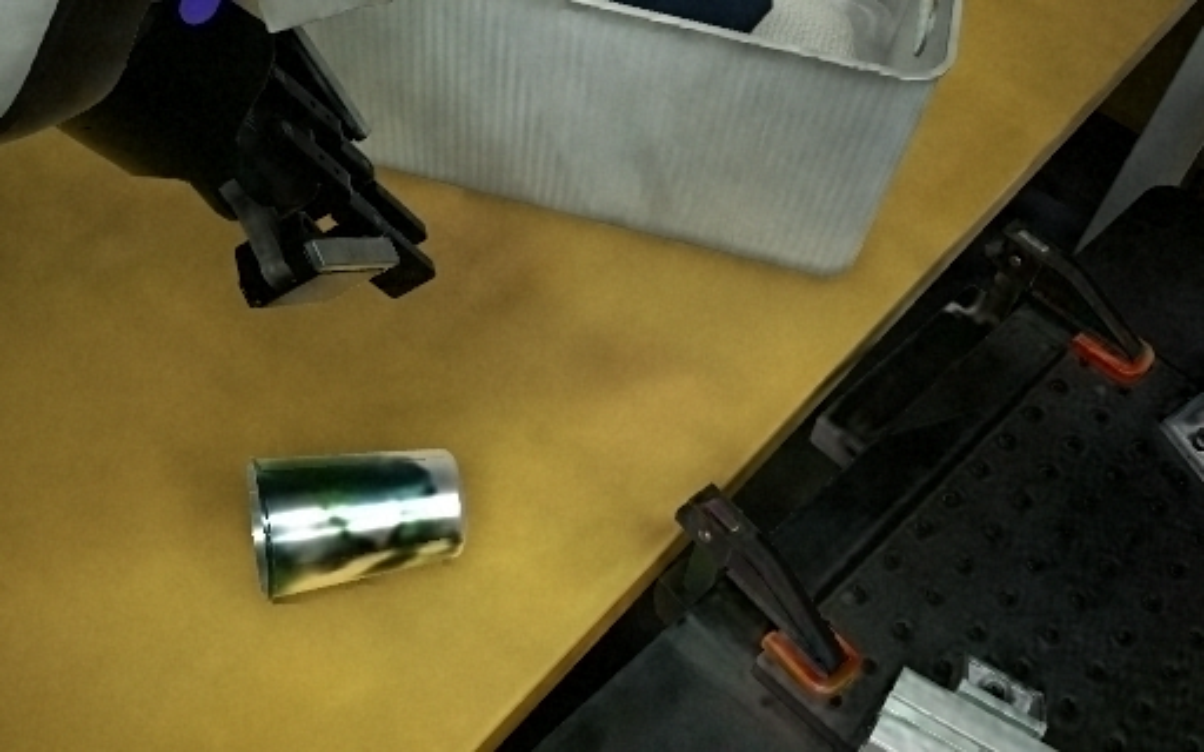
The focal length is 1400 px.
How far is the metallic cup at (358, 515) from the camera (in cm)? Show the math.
True size ≈ 5.6 cm
Opposite edges: (352, 454), (365, 577)
Apparent size = sqrt((365 - 352)^2 + (577 - 454)^2) = 124 px
Distance = focal length * true size / apparent size = 1400 * 5.6 / 124 = 63.2 cm
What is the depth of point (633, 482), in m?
0.711
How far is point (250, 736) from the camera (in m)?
0.609
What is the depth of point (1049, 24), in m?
0.981
